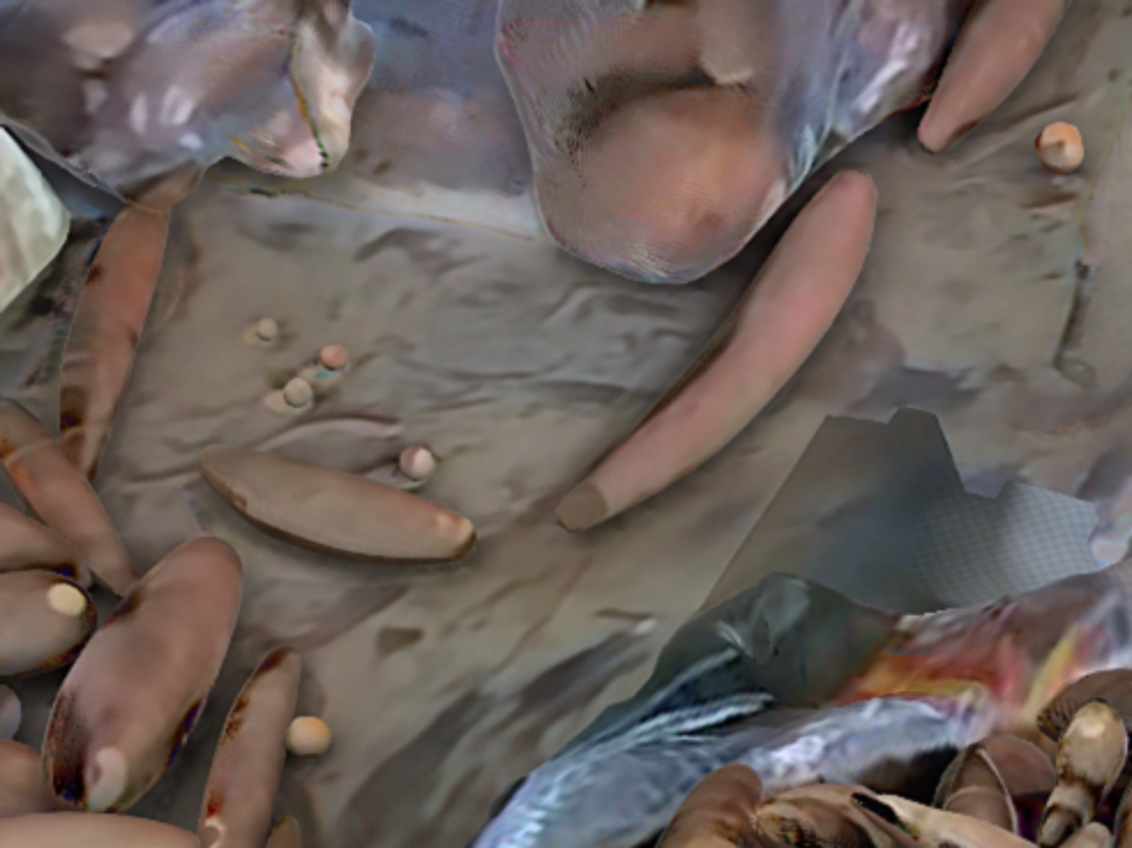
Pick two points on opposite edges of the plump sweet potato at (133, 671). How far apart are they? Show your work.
Real size ~ 4.2 cm
Endpoints: (85, 647), (204, 707)
Size in the image = sqrt((204 - 85)**2 + (707 - 647)**2) = 133 px
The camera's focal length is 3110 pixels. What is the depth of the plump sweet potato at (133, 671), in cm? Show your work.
Distance = focal length * real size / size in the image = 3110 * 4.2 / 133 = 98.2 cm
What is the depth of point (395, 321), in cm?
107.7
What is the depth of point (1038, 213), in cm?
101.3
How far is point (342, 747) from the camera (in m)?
0.98
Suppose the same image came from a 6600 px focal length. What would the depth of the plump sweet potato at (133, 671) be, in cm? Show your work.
Distance = focal length * real size / size in the image = 6600 * 4.2 / 133 = 208.4 cm
